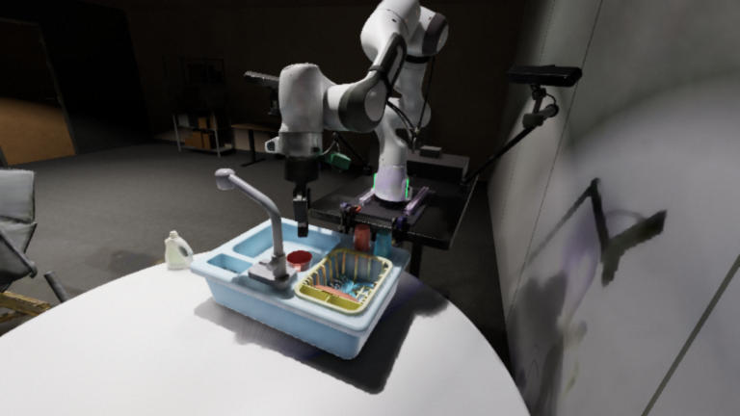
Could you work out the distance between the yellow dish rack at [349, 307] and the turquoise cup at [383, 242]? Round it.
17 cm.

Could you work out the distance between the bottle at [178, 247] and the surface at [621, 407]? Round it.
116 cm.

Could you work out the distance between the surface at [615, 72] and the grey toy faucet at [274, 276]? Round it.
135 cm.

Could you work out the distance between the surface at [417, 263] and the surface at [640, 189]? Round it.
152 cm.

Could you work out the distance between the surface at [74, 333] and the surface at [613, 240]? Round it.
134 cm.

is the grey toy faucet at [274, 276] more distant from the lens than the surface at [621, 407]
Nope.

From where this photo was taken, how far away is the surface at [74, 333]? Round it.
55 cm.

Checking: how far is the yellow dish rack at [349, 307] from my camera right now? Round it.
52 cm.

